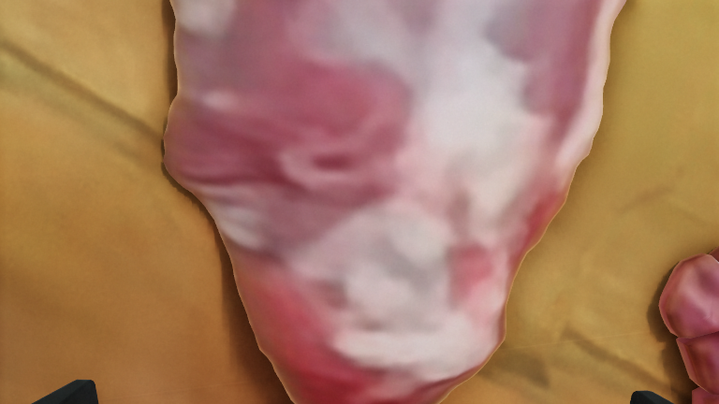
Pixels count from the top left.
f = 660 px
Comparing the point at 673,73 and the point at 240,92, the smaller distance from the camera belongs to the point at 240,92.
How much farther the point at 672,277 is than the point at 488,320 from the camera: 0.026 m.
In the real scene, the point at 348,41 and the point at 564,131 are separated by 0.056 m, point to point.
